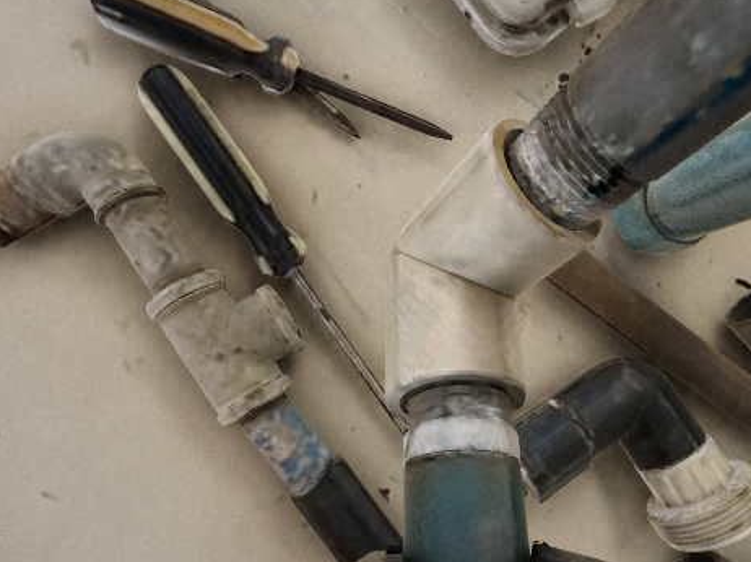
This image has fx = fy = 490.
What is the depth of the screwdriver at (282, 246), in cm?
20.0
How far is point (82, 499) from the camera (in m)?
0.201
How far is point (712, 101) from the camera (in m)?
0.063
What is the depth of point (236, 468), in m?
0.212
